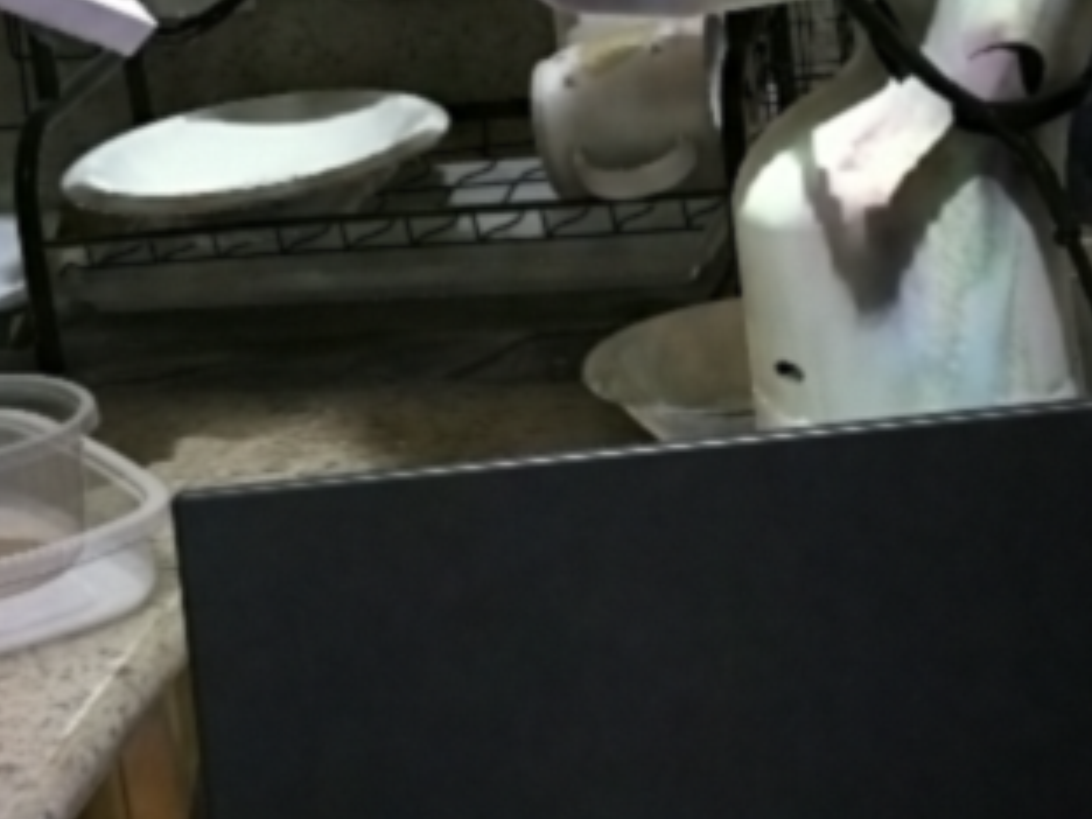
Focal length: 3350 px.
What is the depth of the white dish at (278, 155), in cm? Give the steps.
Real span ≈ 22.1 cm
Opposite edges: (67, 174), (436, 142)
Apparent span = √((436 − 67)² + (174 − 142)²) = 370 px
Depth = focal length × real span / apparent span = 3350 × 22.1 / 370 = 200.1 cm
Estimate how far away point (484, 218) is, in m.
2.002
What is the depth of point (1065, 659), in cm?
70.1
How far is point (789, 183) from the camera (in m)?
1.119
